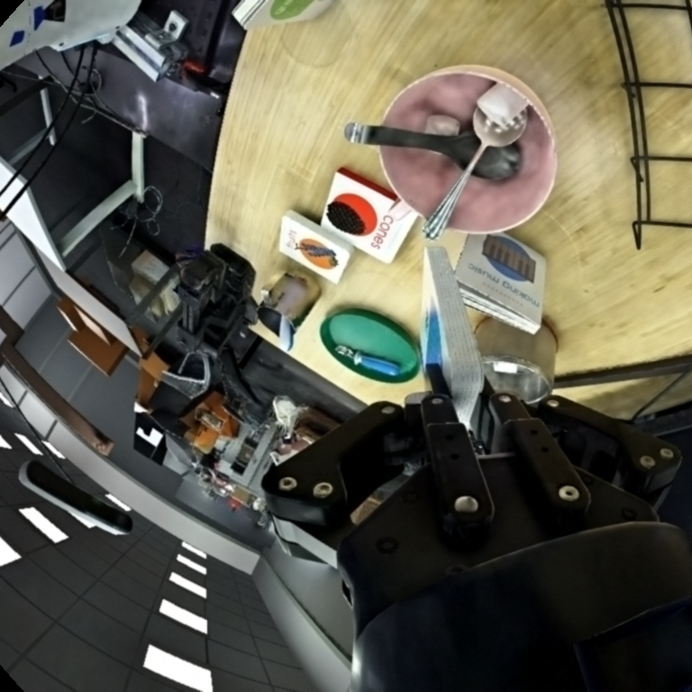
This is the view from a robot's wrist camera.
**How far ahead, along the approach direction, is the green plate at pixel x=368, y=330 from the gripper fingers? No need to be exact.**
0.38 m

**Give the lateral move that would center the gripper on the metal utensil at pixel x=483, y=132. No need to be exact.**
Right: 0.04 m

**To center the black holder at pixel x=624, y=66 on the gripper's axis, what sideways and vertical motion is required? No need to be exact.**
Right: 0.12 m, up: 0.20 m

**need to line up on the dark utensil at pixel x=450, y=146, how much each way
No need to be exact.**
Right: 0.02 m, up: 0.15 m

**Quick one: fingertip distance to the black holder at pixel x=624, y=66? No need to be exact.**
0.23 m

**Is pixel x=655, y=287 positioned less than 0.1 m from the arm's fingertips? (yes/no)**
No

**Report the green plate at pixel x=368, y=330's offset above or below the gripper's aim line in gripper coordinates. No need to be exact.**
Down: 0.09 m

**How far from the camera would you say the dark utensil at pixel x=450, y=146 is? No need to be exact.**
0.25 m

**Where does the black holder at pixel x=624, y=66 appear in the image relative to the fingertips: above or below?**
Above

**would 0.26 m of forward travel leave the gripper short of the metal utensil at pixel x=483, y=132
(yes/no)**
No

